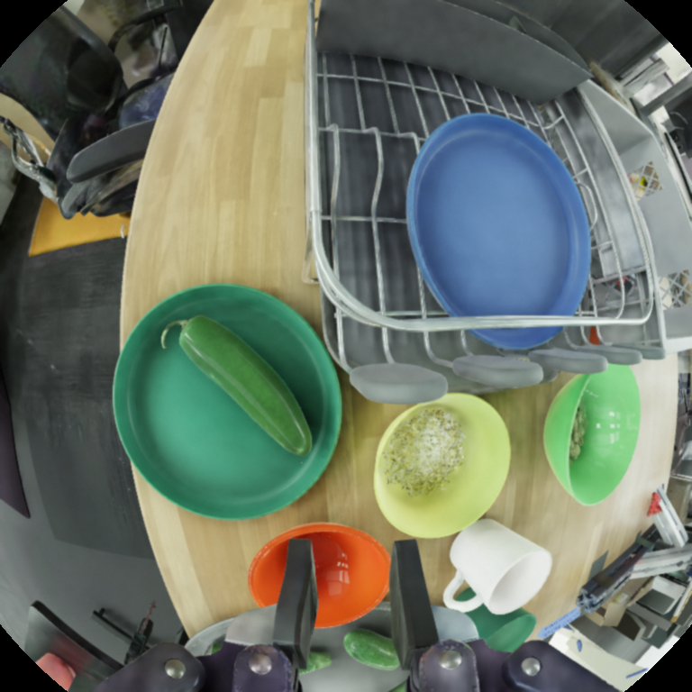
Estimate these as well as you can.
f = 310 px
Operator: How far off is the grey dish rack seen at (611, 191) from whoever took this picture in centimetres?
Robot: 21.1 centimetres
Operator: how far the grey dish rack seen at (611, 191) from the bright green bowl seen at (623, 405)
Answer in centimetres.
Robot: 24.7 centimetres
Operator: The white mug seen at (515, 567) — depth in centimetres?
Robot: 22.1 centimetres
Operator: Along the camera's optical axis, how much farther is the grey plastic crate seen at (669, 219) than pixel (416, 546) in centimetres?
Robot: 20.7 centimetres
Operator: Estimate the distance that separates the grey plastic crate seen at (669, 219) and the white mug seen at (515, 567). Answer in centimetres.
Robot: 59.5 centimetres
